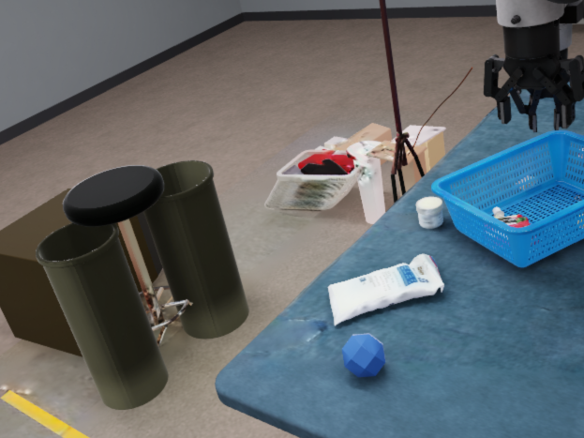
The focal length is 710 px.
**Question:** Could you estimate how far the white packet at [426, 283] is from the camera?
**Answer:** 4.1 feet

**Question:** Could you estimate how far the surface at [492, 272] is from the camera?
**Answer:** 4.2 feet

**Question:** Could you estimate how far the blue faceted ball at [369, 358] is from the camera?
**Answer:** 3.5 feet

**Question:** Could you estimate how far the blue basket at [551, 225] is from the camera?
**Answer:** 4.0 feet

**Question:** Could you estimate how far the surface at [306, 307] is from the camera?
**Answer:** 4.2 feet

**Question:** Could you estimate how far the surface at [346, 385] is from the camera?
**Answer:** 3.6 feet

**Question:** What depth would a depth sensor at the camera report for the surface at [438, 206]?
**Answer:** 4.7 feet

